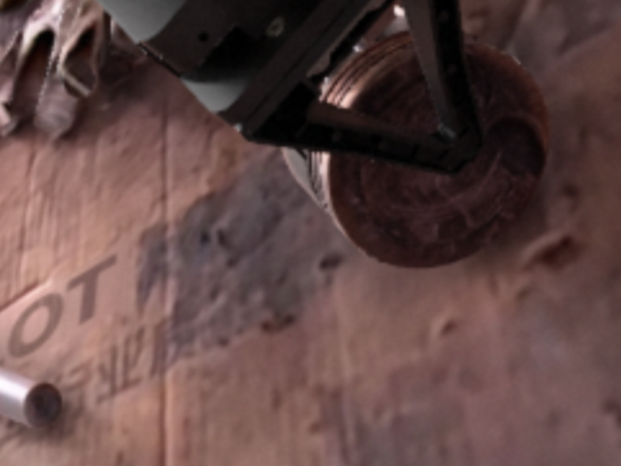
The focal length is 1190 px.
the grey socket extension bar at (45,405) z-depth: 0.474m
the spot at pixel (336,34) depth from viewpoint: 0.262m
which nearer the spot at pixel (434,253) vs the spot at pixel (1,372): the spot at pixel (434,253)
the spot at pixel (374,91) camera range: 0.333m
